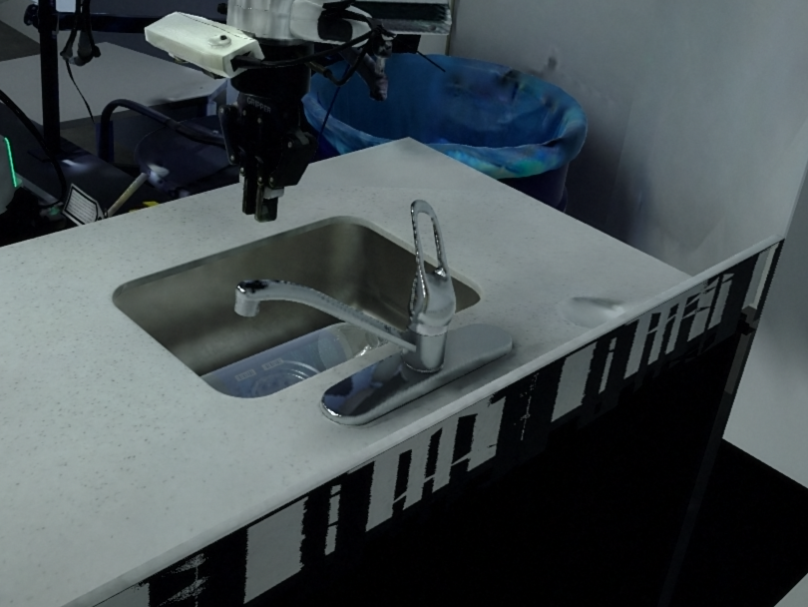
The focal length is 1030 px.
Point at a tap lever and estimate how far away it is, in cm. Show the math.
Pixel: (430, 306)
Edges: (430, 325), (434, 211)
Apparent size = √((434 - 430)² + (325 - 211)²) = 114 px
Physical size ≈ 12.0 cm
Depth = focal length · physical size / apparent size = 1030 · 12.0 / 114 = 108.4 cm
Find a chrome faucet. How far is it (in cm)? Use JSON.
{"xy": [247, 296], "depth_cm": 90.4}
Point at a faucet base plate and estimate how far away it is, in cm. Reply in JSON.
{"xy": [352, 403], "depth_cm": 99.6}
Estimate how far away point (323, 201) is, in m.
1.41
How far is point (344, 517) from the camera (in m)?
0.80
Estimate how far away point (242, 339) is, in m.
1.34
